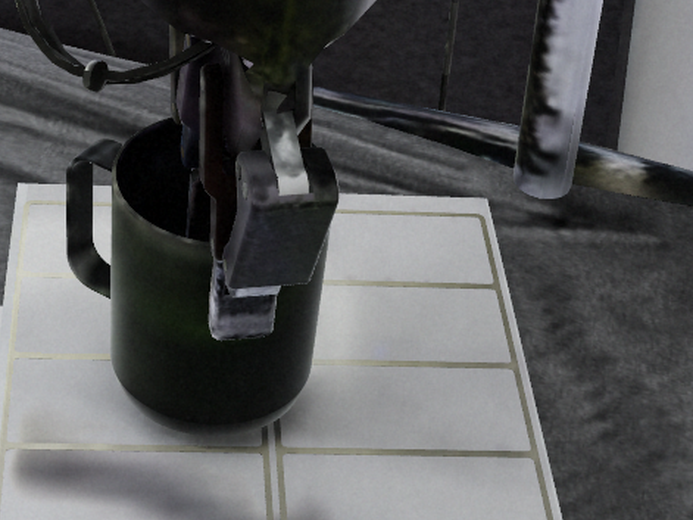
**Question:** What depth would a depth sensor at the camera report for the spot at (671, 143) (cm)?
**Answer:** 132.3 cm

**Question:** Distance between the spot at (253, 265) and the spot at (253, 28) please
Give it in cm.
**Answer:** 7.8 cm

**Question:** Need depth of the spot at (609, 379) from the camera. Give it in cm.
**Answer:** 73.1 cm

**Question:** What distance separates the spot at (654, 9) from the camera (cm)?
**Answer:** 182.6 cm

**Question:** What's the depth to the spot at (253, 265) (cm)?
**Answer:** 54.2 cm

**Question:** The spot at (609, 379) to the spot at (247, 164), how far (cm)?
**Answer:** 26.8 cm

